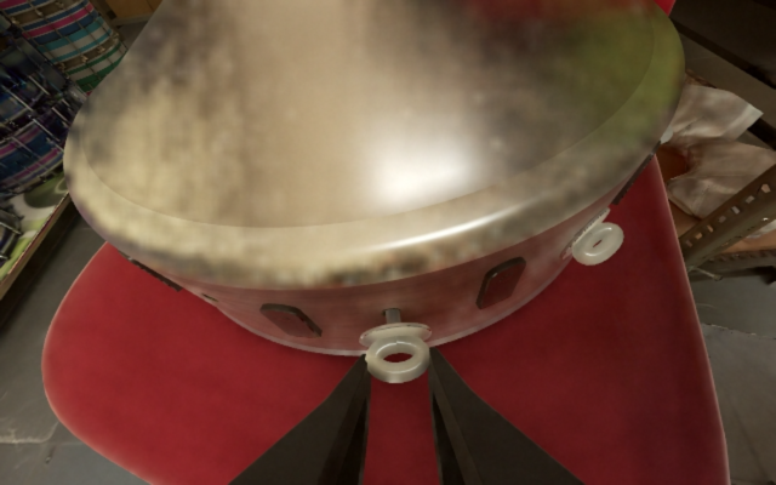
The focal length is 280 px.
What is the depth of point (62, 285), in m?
0.793
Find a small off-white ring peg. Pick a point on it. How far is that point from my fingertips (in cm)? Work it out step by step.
Where the fingertips would meet: at (399, 364), depth ~ 10.9 cm
Small off-white ring peg: at (406, 340), depth ~ 10.2 cm
Ahead = object depth - fingertip depth = 10.2 - 10.9 = -0.7 cm
Right of the fingertips ~ 0.3 cm
Down from the fingertips ~ -1.2 cm
Straight-line distance = sqrt(ahead**2 + right**2 + down**2) = sqrt((-0.7)**2 + 0.3**2 + (-1.2)**2) = 1.4 cm
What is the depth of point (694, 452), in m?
0.120
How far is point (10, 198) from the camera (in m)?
0.908
